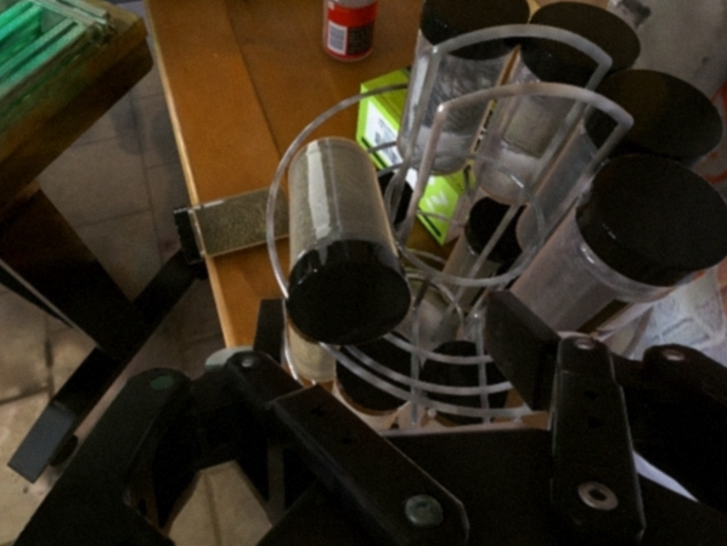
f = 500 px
How far into the scene is the wire spice rack at pixel [424, 314], counting from the camera?
[A] 3.6 inches [B] 1.8 inches [C] 7.4 inches [D] 15.3 inches
[D] 15.3 inches

Can you measure the spice jar at pixel [604, 277] to the wire spice rack at pixel [424, 314]?
[A] 2.6 inches [B] 4.8 inches [C] 1.4 inches [D] 8.8 inches
[D] 8.8 inches

Which lies at the greater depth: the point at [230, 62] or the spice jar at pixel [604, 277]?
[A] the spice jar at pixel [604, 277] [B] the point at [230, 62]
[B] the point at [230, 62]

Would the point at [598, 468] be more than 4.8 inches from the camera in this shot?
[A] No [B] Yes
[A] No

